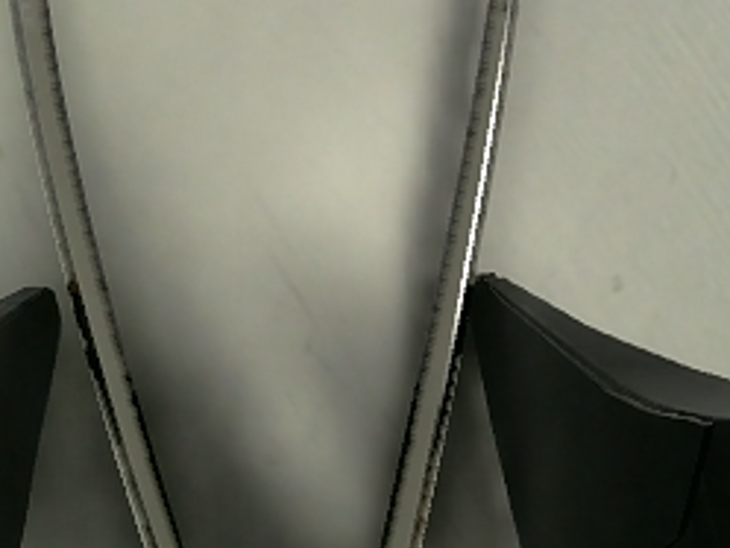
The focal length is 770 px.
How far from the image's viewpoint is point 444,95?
16.7 centimetres

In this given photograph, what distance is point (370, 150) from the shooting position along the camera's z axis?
0.541ft

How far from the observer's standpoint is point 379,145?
6.50 inches

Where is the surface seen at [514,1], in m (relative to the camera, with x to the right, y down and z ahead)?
(0.029, -0.051, 0.139)

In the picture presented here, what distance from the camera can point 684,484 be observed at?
72 mm

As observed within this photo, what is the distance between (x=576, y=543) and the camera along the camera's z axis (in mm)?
103

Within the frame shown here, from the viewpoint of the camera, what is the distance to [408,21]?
0.168 metres

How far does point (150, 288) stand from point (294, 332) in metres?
0.032

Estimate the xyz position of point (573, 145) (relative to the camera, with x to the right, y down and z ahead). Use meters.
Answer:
(0.047, -0.029, 0.170)

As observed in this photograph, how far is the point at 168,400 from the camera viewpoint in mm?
157

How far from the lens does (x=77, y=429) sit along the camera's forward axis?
155mm

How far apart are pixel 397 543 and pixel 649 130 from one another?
109 mm

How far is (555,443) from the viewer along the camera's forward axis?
0.110 m

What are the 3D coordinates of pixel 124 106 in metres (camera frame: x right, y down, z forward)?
(-0.053, -0.036, 0.160)

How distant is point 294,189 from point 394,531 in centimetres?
7.5
